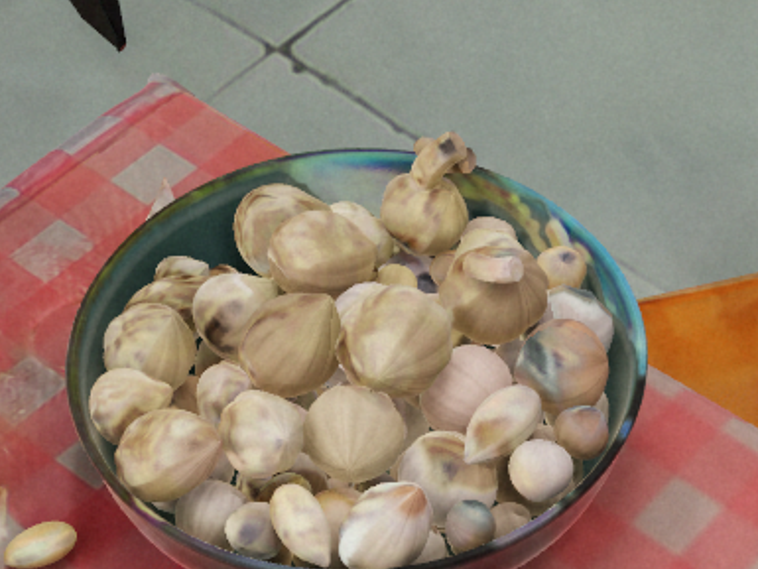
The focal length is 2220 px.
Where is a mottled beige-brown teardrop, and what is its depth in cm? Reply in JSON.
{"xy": [158, 461], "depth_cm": 93.0}
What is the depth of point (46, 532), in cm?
101.5
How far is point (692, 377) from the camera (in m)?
1.505
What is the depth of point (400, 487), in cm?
91.7
